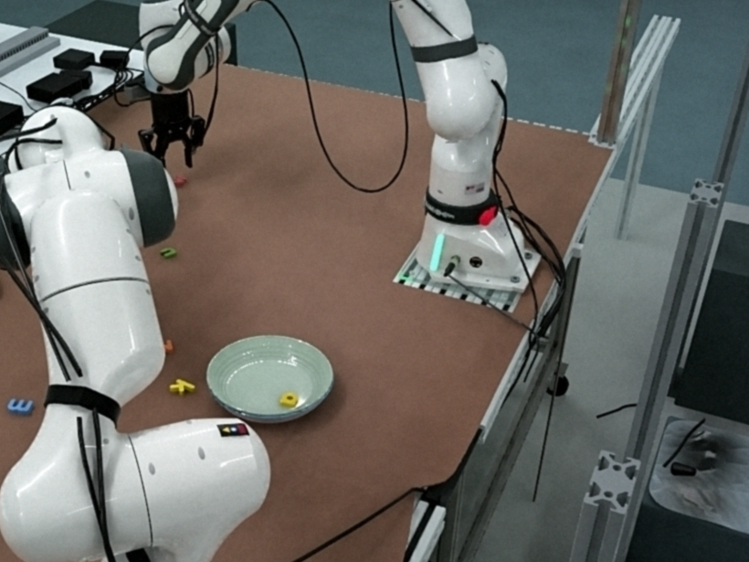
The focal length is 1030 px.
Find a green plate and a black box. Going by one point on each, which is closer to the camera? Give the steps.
Green plate: at (302, 373), depth ≈ 165.9 cm
Black box: at (11, 114), depth ≈ 236.8 cm
Depths: 165.9 < 236.8
Answer: green plate
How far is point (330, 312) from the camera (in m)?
1.822
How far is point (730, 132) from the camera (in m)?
2.389
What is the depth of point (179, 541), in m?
0.970
